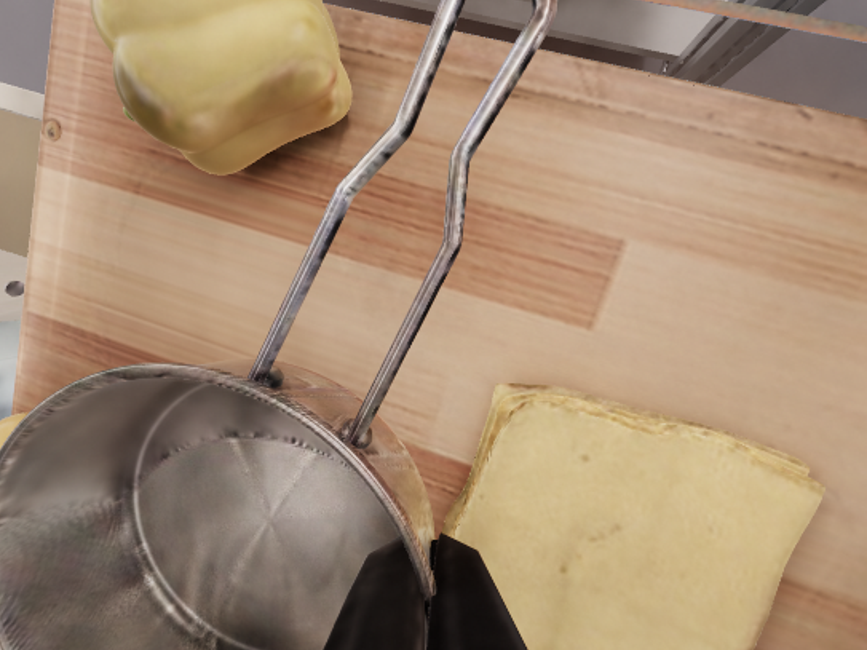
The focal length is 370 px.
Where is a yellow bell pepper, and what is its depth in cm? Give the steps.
Pixel: (227, 27)
Opposite edges: (116, 90), (331, 19)
Apparent span = sqrt((331 - 116)^2 + (90 - 19)^2) = 226 px
Actual span: about 5.7 cm
Distance = focal length * actual span / apparent span = 370 * 5.7 / 226 = 9.3 cm
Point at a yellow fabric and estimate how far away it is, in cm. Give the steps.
Pixel: (660, 607)
Opposite edges: (463, 489), (771, 605)
Apparent span = sqrt((771 - 463)^2 + (605 - 489)^2) = 329 px
Actual span: about 10.6 cm
Distance = focal length * actual span / apparent span = 370 * 10.6 / 329 = 11.9 cm
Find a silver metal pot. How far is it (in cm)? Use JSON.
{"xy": [184, 578], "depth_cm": 10.7}
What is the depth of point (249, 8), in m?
0.093
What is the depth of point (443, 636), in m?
0.056
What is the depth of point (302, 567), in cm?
10.1
